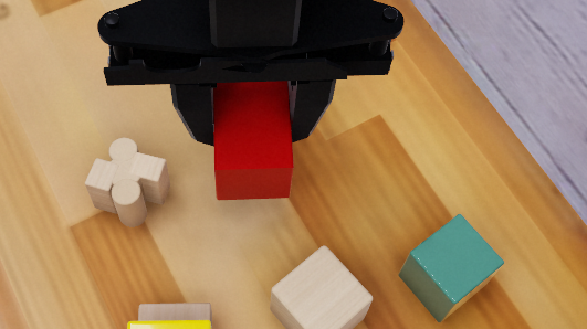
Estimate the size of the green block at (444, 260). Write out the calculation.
Real size ≈ 2.9 cm
Edges: (426, 239), (473, 294)
Size in the image = √((473 - 426)² + (294 - 239)²) = 72 px
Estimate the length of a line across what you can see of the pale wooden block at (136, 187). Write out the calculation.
Real size ≈ 3.7 cm
Edges: (93, 162), (163, 203)
Size in the image = √((163 - 93)² + (203 - 162)²) = 81 px
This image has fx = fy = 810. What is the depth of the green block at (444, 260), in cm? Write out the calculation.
Distance from the camera = focal length × real size / size in the image = 810 × 2.9 / 72 = 32.6 cm
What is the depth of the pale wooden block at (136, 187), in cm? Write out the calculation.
Distance from the camera = focal length × real size / size in the image = 810 × 3.7 / 81 = 37.0 cm
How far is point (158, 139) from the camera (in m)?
0.379
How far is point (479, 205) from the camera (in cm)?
37.2
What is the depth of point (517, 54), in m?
0.362
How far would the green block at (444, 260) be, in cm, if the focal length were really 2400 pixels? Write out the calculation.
Distance from the camera = focal length × real size / size in the image = 2400 × 2.9 / 72 = 96.7 cm
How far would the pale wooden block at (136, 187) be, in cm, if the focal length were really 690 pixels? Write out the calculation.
Distance from the camera = focal length × real size / size in the image = 690 × 3.7 / 81 = 31.5 cm
